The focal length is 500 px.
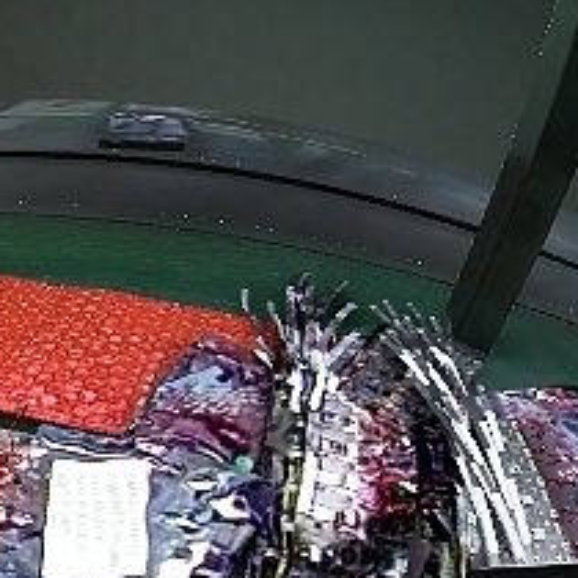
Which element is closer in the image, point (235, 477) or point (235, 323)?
point (235, 477)

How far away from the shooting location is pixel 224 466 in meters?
0.226

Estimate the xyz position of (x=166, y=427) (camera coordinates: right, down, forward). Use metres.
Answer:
(-0.064, 0.071, 0.244)

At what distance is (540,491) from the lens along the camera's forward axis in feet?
0.820

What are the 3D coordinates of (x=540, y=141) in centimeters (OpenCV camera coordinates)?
(17.7, -11.5, 31.9)

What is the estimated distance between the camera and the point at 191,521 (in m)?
0.197

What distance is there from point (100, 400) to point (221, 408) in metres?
0.072

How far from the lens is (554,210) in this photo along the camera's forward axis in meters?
0.344

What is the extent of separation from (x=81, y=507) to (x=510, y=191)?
13.81 inches

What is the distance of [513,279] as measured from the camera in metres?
0.374

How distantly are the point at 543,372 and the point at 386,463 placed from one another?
0.244 meters

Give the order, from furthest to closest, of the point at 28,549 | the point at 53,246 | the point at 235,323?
the point at 53,246
the point at 235,323
the point at 28,549

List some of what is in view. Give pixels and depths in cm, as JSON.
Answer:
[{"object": "silver bag", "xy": [100, 510], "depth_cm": 19.7}]

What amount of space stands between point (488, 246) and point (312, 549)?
0.894 ft

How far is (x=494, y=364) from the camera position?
40.6cm

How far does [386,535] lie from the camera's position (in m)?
0.219

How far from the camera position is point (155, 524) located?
0.636 feet

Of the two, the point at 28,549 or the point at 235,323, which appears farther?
the point at 235,323
